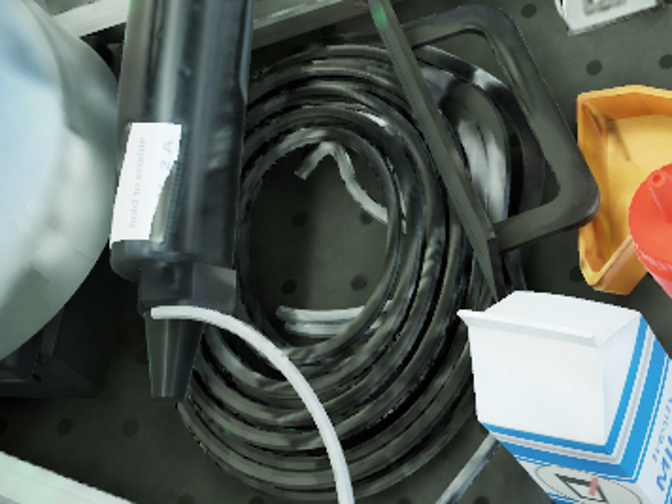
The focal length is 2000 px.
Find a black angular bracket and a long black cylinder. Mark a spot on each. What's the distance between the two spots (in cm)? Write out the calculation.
Black angular bracket: at (487, 248), depth ≈ 58.8 cm
Long black cylinder: at (189, 82), depth ≈ 64.4 cm
Difference across the image ≈ 10.9 cm
Depth difference = 64.4 − 58.8 = 5.6 cm
Total distance = √(difference across the image² + depth difference²) = √(10.9² + 5.6²) = 12.3 cm
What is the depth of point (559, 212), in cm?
62.0
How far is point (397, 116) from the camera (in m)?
0.673
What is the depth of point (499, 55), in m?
0.656
